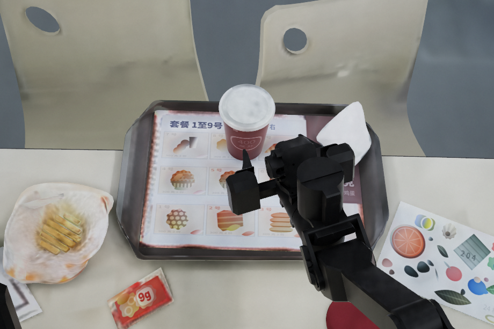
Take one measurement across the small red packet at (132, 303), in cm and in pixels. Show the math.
Physical span: about 9.0 cm
Opposite edges: (112, 315), (167, 284)
Apparent span = sqrt((167 - 112)^2 + (315 - 284)^2) = 63 px
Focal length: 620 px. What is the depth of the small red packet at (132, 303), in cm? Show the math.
Distance from the camera = focal length * physical span / apparent span = 620 * 9.0 / 63 = 88.6 cm
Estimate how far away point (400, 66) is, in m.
1.366
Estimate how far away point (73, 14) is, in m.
1.172
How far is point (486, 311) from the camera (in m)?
0.969
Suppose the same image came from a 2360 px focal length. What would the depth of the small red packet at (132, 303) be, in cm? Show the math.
Distance from the camera = focal length * physical span / apparent span = 2360 * 9.0 / 63 = 337.1 cm
